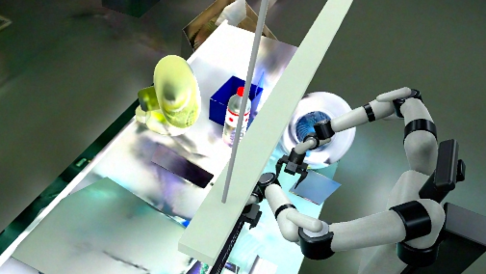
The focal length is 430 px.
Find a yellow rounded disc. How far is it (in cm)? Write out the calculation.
Pixel: (172, 71)
Edges: (158, 62), (182, 133)
Span in the image = sqrt((182 - 158)**2 + (133 - 62)**2) = 75 px
Real span ~ 23.7 cm
Depth = focal length * real span / span in the image = 430 * 23.7 / 75 = 135.9 cm
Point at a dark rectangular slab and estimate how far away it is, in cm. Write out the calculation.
Pixel: (172, 165)
Edges: (154, 152), (209, 182)
Span in the image = sqrt((209 - 154)**2 + (182 - 152)**2) = 63 px
Real span ~ 19.7 cm
Depth = focal length * real span / span in the image = 430 * 19.7 / 63 = 134.5 cm
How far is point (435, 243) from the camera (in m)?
1.049
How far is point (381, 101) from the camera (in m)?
1.459
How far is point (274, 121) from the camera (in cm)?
97.2
